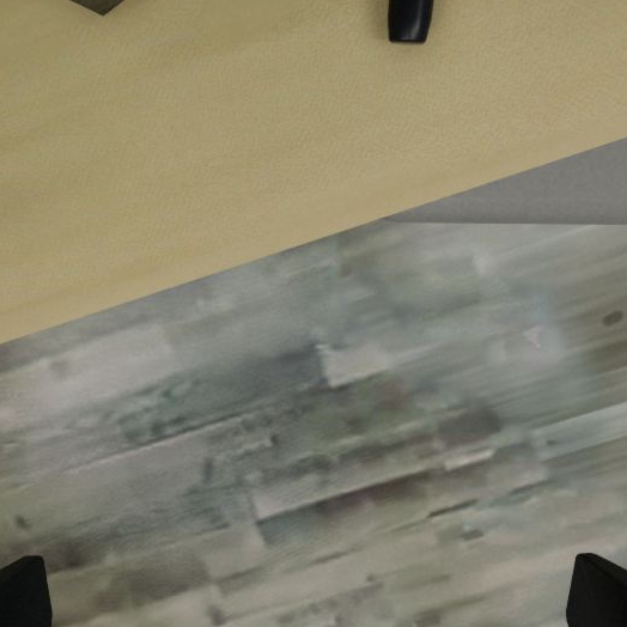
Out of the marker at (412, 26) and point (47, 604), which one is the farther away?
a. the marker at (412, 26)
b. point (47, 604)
a.
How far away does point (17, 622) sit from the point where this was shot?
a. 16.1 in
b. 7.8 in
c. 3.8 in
c.
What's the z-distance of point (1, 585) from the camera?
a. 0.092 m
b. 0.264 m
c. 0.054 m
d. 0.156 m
a.
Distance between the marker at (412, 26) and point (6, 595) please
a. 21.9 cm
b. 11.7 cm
a.
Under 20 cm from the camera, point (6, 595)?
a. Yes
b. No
a.
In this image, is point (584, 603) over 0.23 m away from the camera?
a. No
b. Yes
a.
